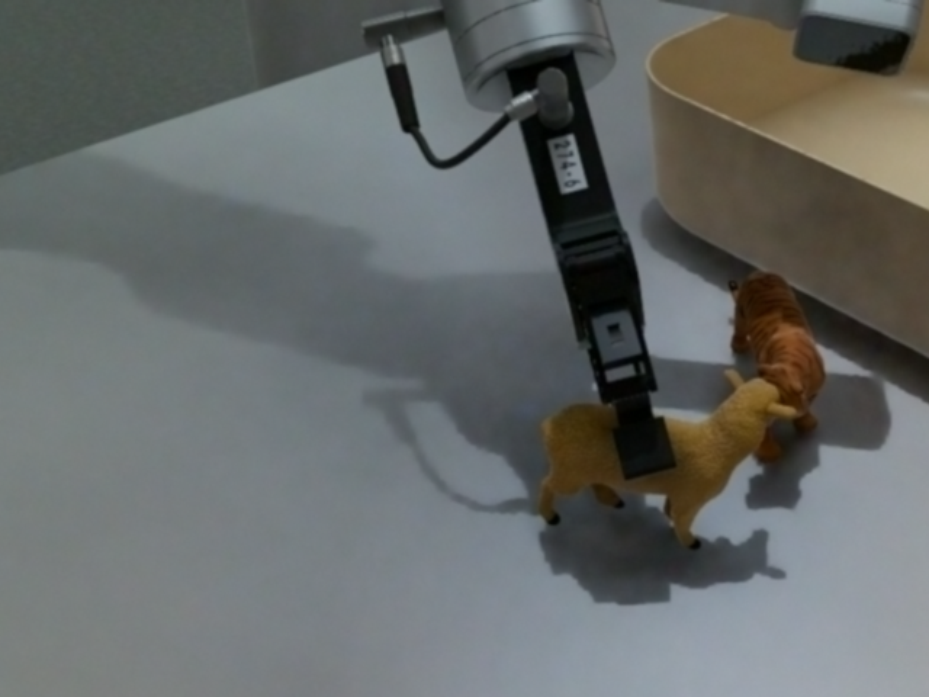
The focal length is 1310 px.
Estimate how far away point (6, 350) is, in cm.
58.2
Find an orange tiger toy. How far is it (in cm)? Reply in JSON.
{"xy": [796, 373], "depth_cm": 48.5}
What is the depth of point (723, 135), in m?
0.587
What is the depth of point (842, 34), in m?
0.465
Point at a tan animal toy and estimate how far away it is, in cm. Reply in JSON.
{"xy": [709, 466], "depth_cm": 44.7}
